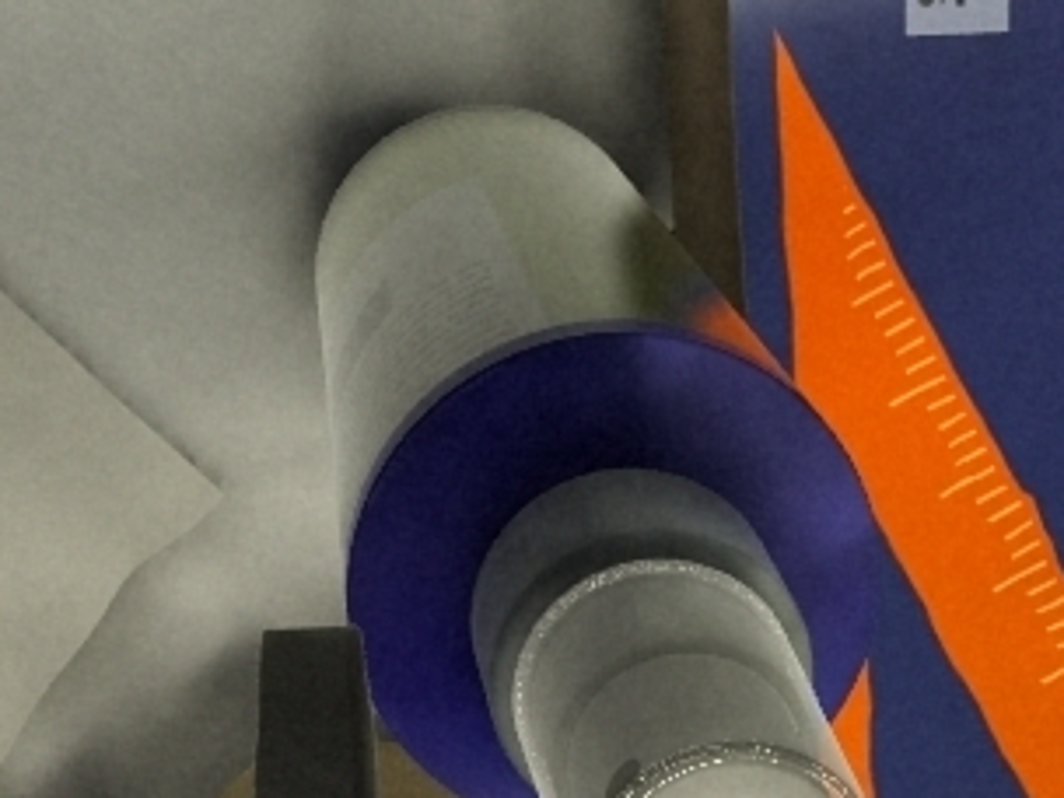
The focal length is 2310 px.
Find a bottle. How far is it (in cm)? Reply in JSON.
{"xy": [624, 376], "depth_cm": 21.0}
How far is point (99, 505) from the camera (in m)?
0.350
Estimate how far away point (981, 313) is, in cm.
30.9
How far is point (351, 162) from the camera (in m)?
0.346
